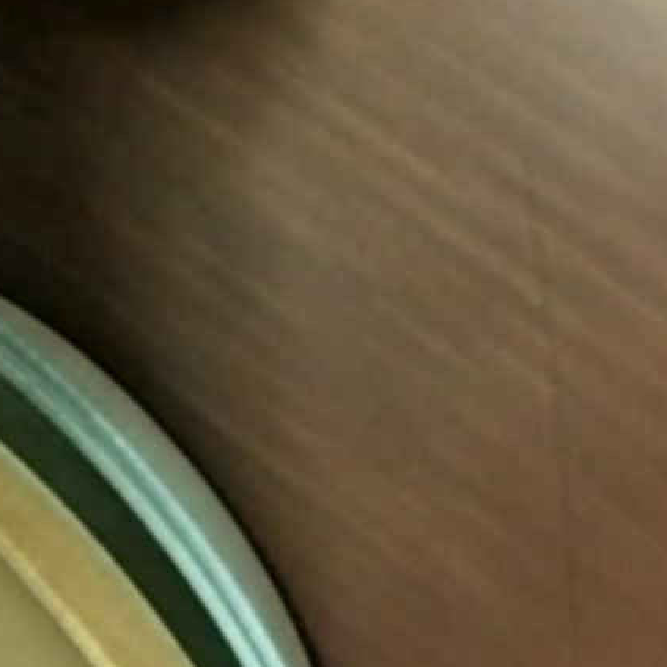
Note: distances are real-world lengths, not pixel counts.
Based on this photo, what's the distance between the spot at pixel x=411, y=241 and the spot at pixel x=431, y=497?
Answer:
3.5 centimetres
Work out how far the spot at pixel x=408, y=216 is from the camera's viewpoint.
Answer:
10.0 centimetres
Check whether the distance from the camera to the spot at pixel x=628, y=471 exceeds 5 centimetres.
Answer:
yes
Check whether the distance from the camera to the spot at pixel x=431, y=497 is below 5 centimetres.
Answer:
no
